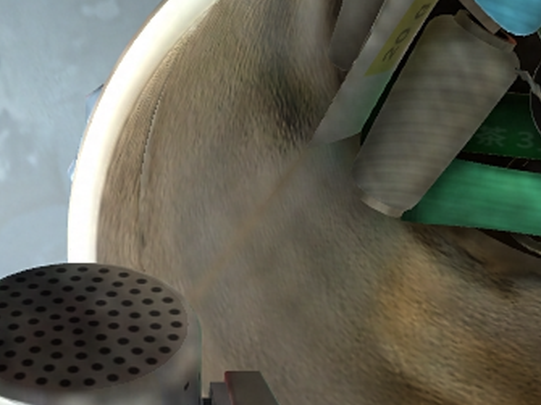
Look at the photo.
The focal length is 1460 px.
So how far away from us is the small grey cylinder near column 433, row 91 in this picture? Round it.
=> 32cm or so.
i need the depth for pixel column 393, row 320
Round it.
=> Maybe 32cm.
Tell me how far it is between pixel column 81, row 289 and the small grey cylinder near column 433, row 91. Round it.
=> Close to 15cm.
What's the camera's distance to pixel column 13, row 318? Round it.
=> Approximately 17cm.
depth from camera for pixel column 351, row 102
Round it.
=> 32cm.
quick q: pixel column 81, row 289 under 9.2cm from the cam?
=> No.
From this vantage point, how far off is pixel column 309, row 210? Round it.
=> Depth: 32cm.
